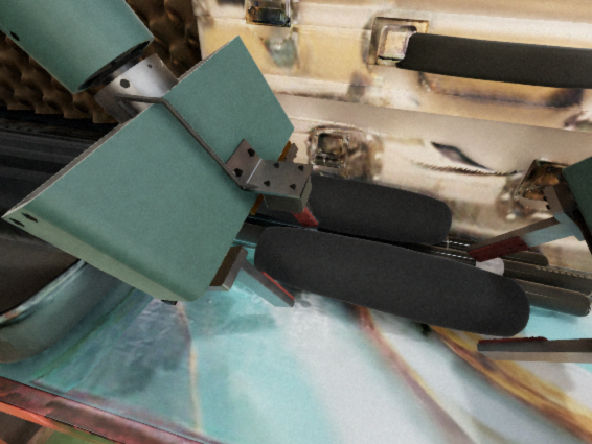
Q: Checking: how far is the slim black microphone @ x=565, y=300 from the black foam microphone @ x=279, y=254 (millimeters)?
A: 252
Q: How long is the black foam microphone @ x=279, y=254 please (millimeters)?
A: 210
Q: narrower than 30 mm, the black foam microphone @ x=279, y=254?
A: No
Q: i need the depth for the black foam microphone @ x=279, y=254
Use millimeters.
A: 223
